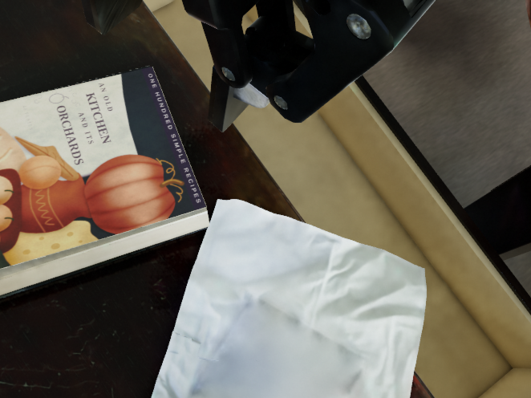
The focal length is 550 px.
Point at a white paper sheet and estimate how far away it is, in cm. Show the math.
Pixel: (337, 332)
Edge pixels: (178, 316), (410, 391)
Apparent span = √((410 - 178)² + (391 - 316)²) = 244 px
Physical span ≈ 20.9 cm
Distance from the camera = focal length × physical span / apparent span = 550 × 20.9 / 244 = 47.1 cm
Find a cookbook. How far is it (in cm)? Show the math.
Pixel: (141, 186)
Edge pixels: (15, 98), (72, 271)
Apparent span = √((72 - 15)² + (271 - 98)²) = 182 px
Physical span ≈ 13.8 cm
Distance from the camera = focal length × physical span / apparent span = 550 × 13.8 / 182 = 41.7 cm
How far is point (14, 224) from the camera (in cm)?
38.1
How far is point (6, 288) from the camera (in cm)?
39.5
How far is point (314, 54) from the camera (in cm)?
12.9
